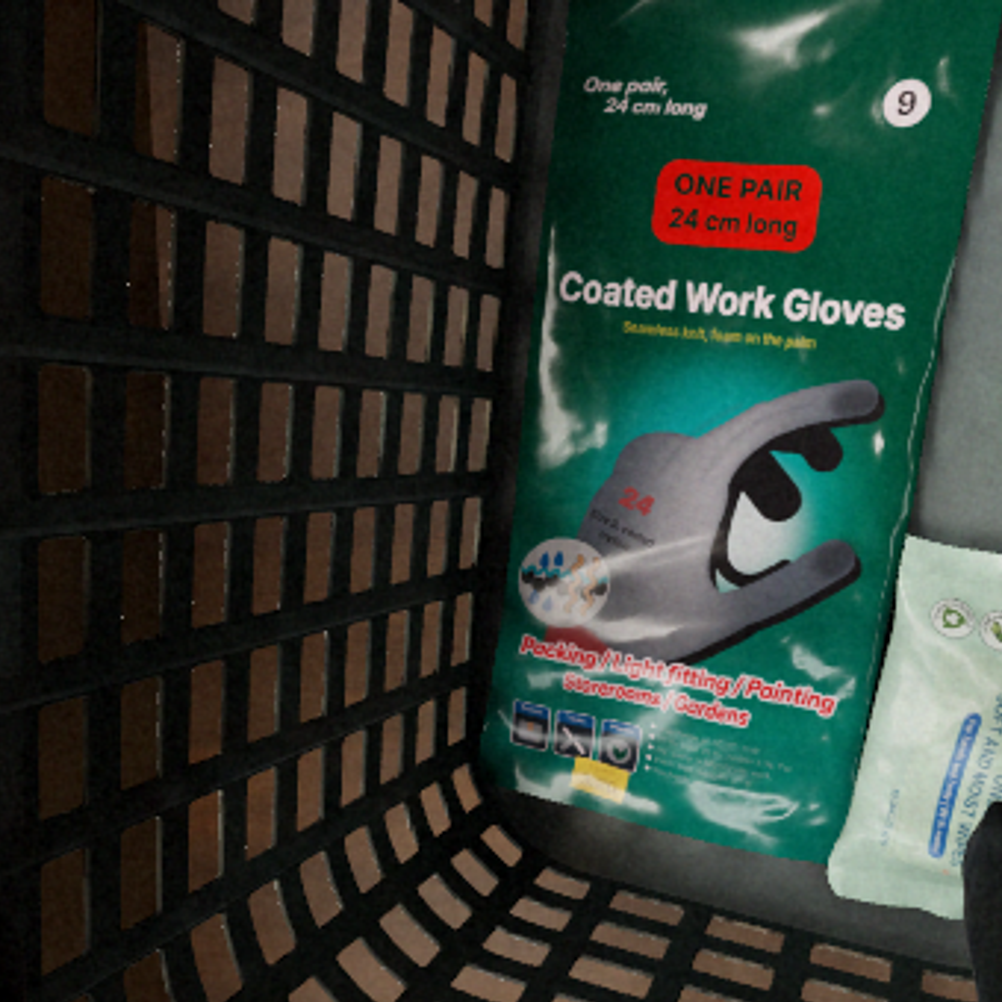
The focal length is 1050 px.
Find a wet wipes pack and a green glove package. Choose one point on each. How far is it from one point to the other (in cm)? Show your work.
Wet wipes pack: at (974, 664), depth ≈ 32.7 cm
Green glove package: at (738, 169), depth ≈ 34.8 cm
Gap across the image ≈ 17.7 cm
Depth gap = 34.8 - 32.7 = 2.1 cm
Total distance = sqrt(gap across the image^2 + depth gap^2) = sqrt(17.7^2 + 2.1^2) = 17.8 cm
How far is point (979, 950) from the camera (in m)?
0.092
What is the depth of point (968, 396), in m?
0.340
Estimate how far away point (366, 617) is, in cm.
33.0
